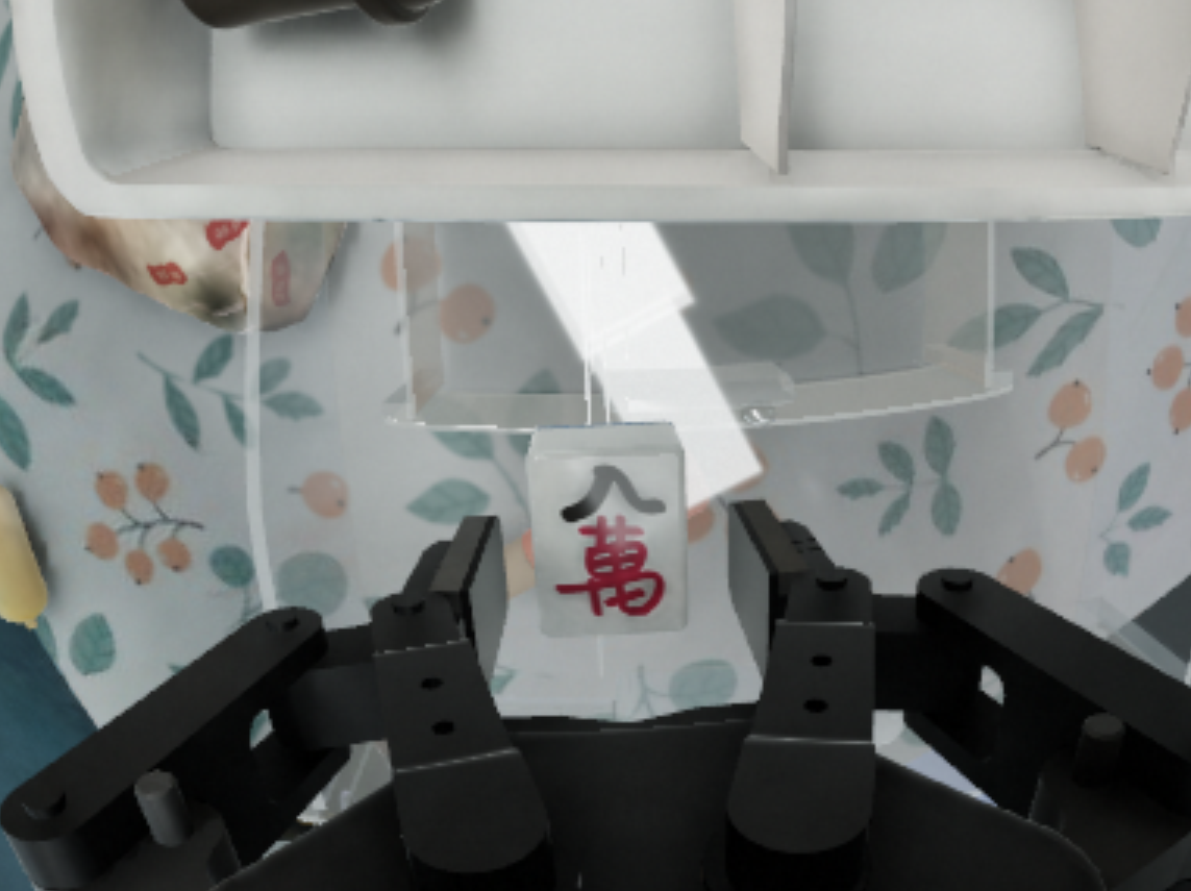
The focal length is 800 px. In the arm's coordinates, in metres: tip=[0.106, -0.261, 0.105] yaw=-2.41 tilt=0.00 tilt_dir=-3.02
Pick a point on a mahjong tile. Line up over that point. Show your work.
Mahjong tile: pixel (582, 483)
Spot straight below the gripper: (615, 546)
Error right in the picture ≈ -0.006 m
Error up in the picture ≈ 0.015 m
Picture right, in the arm's axes = (cos(yaw), sin(yaw)) = (cos(-2.41), sin(-2.41)) = (-0.744, -0.668)
Picture up, in the arm's axes = (-sin(yaw), cos(yaw)) = (0.668, -0.744)
Move = error right * picture right + error up * picture up = -0.006 * (-0.744, -0.668) + 0.015 * (0.668, -0.744) = (0.014, -0.007) m
Target = tip + move = (0.106, -0.261) + (0.014, -0.007) = (0.120, -0.268) m
Distance to move = sqrt(0.014^2 + (-0.007)^2) = 0.016 m
Already lined up (within 0.02 m)? 0.016 < 0.02, so yes
